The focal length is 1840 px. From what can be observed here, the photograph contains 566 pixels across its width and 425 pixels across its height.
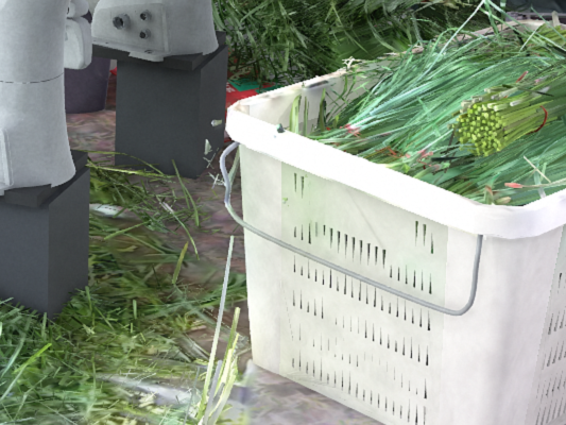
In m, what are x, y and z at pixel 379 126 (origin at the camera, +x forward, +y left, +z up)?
(2.328, -0.122, 0.108)

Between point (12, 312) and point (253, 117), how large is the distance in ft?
1.332

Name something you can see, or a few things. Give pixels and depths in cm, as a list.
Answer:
- chive bunches (390, 102): 228.9 cm

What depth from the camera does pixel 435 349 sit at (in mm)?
2153

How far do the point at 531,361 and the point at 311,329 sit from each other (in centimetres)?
29.3

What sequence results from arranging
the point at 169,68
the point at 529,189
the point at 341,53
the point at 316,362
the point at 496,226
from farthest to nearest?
the point at 341,53, the point at 169,68, the point at 316,362, the point at 529,189, the point at 496,226

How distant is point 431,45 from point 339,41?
95.7 cm

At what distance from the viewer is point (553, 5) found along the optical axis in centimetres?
374.3

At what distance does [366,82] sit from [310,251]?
282 mm

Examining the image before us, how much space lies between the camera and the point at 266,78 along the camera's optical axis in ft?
10.919

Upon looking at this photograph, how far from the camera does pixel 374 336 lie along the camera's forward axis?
87.33 inches

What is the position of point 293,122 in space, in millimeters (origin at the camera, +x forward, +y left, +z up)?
(2321, -13, 113)

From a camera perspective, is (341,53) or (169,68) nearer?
(169,68)

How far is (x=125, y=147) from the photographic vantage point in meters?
2.963

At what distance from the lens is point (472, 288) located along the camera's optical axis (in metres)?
2.037

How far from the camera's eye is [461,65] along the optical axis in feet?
7.977

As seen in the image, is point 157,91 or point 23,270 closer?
point 23,270

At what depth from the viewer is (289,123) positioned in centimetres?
232.2
